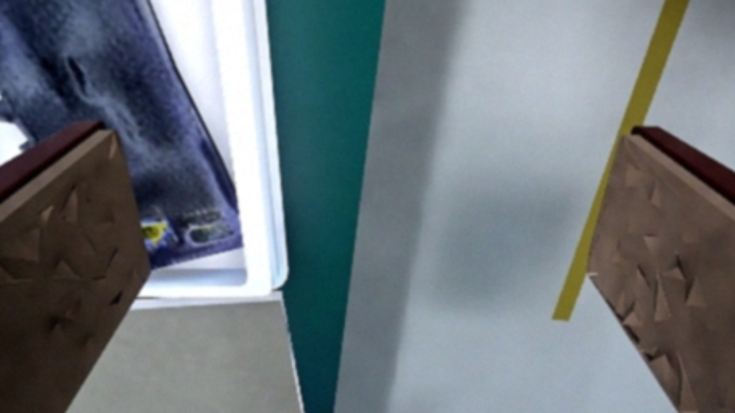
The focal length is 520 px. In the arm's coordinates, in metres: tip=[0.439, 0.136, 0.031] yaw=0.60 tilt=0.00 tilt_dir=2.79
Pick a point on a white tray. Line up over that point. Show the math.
White tray: pixel (225, 39)
Spot straight below the gripper: (368, 73)
Gap right in the picture ≈ -0.036 m
Gap up in the picture ≈ 0.010 m
Picture right, in the arm's axes = (cos(yaw), sin(yaw)) = (cos(0.60), sin(0.60)) = (0.825, 0.565)
Picture up, in the arm's axes = (-sin(yaw), cos(yaw)) = (-0.565, 0.825)
Move = gap right * picture right + gap up * picture up = -0.036 * (0.825, 0.565) + 0.010 * (-0.565, 0.825) = (-0.035, -0.012) m
Target = tip + move = (0.439, 0.136) + (-0.035, -0.012) = (0.404, 0.124) m
Distance to move = sqrt((-0.035)^2 + (-0.012)^2) = 0.037 m
Lined up before the move (within 0.02 m)? 0.037 >= 0.02, so no
